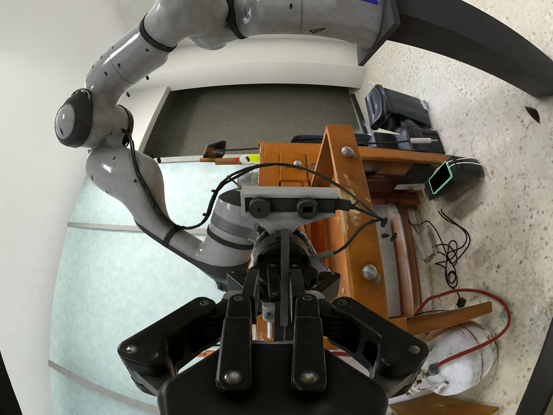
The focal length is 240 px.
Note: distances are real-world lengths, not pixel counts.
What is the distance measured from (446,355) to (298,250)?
75.9 centimetres

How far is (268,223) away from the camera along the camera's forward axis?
0.333 metres

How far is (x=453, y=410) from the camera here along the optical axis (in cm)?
51.5

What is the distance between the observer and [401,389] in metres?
0.073

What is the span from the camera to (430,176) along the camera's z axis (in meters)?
1.146

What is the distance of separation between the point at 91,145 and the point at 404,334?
57.1 cm

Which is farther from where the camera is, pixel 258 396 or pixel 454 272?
pixel 454 272

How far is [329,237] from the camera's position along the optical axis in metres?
0.850

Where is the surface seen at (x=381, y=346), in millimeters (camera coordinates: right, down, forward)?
(44, 58, 81)

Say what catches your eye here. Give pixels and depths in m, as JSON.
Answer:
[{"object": "dark plastic bin", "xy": [386, 101], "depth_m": 0.999}, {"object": "power strip", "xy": [427, 234], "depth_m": 1.147}, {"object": "red gas hose", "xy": [494, 297], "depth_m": 0.611}, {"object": "phone", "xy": [436, 186], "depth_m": 0.884}, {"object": "dark grey thin strip", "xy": [285, 275], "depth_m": 0.163}]

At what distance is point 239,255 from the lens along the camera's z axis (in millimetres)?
415

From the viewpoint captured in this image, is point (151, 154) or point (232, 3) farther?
point (151, 154)

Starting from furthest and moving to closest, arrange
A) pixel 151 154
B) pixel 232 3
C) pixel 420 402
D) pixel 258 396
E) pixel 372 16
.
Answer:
1. pixel 420 402
2. pixel 151 154
3. pixel 232 3
4. pixel 372 16
5. pixel 258 396

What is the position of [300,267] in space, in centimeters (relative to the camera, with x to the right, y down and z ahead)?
(2.9, 7.2, 27.8)

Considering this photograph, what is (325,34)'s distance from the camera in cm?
36.5

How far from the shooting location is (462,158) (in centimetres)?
76.6

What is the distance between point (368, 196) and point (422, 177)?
90.2 cm

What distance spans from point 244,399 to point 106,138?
0.524 metres
